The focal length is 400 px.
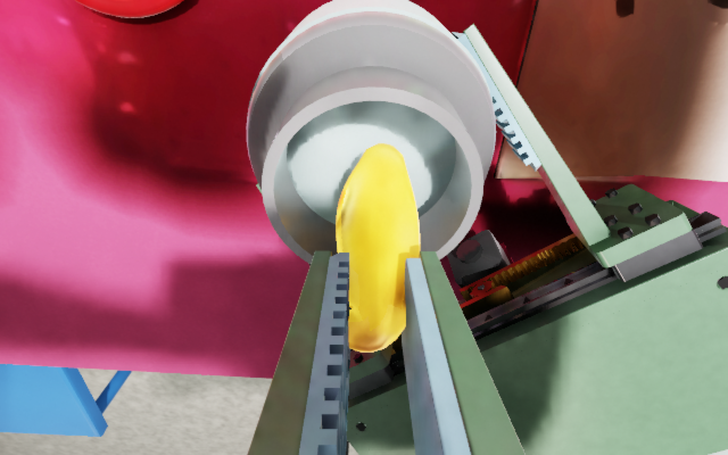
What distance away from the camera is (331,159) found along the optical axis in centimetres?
13.2

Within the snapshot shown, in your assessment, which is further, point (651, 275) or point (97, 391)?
point (97, 391)

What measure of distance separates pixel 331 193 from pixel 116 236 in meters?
0.15

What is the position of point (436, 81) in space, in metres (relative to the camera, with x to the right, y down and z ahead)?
(0.019, -0.039, 0.105)

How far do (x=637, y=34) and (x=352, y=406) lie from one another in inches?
7.49

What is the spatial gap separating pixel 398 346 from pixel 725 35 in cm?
18.5

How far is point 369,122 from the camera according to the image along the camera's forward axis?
0.12m

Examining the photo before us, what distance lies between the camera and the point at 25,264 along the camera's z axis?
0.24 metres

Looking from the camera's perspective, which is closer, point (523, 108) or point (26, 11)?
point (523, 108)

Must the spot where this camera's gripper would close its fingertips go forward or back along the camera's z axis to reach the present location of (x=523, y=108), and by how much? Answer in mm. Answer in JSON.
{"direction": "forward", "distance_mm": 31}

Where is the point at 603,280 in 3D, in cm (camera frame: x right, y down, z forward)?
(7.9, 1.7, 13.0)

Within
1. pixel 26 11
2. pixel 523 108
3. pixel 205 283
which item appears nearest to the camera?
pixel 523 108

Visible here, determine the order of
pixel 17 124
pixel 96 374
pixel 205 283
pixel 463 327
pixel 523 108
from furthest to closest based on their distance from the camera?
pixel 96 374 > pixel 205 283 > pixel 17 124 > pixel 523 108 > pixel 463 327

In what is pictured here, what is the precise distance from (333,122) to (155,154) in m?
0.12

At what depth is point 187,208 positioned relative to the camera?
0.21 meters

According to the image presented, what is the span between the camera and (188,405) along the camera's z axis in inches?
64.90

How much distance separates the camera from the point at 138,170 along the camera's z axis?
0.20 metres

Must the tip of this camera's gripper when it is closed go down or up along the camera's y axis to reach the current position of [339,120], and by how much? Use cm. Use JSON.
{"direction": "up", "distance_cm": 5.0}

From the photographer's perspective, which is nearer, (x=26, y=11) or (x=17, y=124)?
(x=26, y=11)

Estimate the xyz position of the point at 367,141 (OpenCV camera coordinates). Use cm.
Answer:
(0.1, -2.8, 12.8)

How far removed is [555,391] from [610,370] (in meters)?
0.02

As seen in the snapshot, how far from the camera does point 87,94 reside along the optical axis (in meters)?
0.18

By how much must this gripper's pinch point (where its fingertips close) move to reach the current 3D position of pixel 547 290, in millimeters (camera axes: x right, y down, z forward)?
(63, 6, 52)

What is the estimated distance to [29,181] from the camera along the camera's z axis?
20.3 centimetres

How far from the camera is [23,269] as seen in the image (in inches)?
9.35

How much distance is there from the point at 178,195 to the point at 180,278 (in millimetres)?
60

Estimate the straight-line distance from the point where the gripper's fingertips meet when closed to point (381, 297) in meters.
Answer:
0.007
